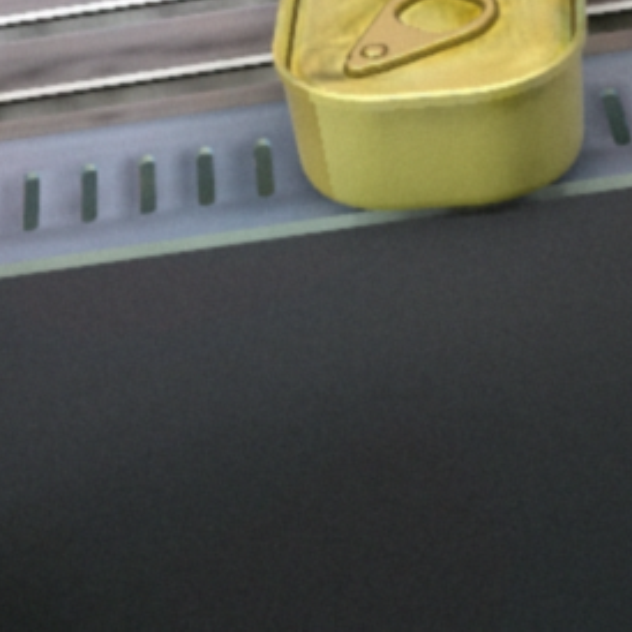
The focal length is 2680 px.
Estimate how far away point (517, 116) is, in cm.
46.4
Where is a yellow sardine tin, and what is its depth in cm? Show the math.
Pixel: (487, 77)
Edge pixels: (276, 13), (585, 13)
Apparent size = 585 - 276 = 309 px
Actual size ~ 5.6 cm
Distance = focal length * actual size / apparent size = 2680 * 5.6 / 309 = 48.6 cm
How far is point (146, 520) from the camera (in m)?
0.422
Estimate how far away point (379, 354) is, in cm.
44.7
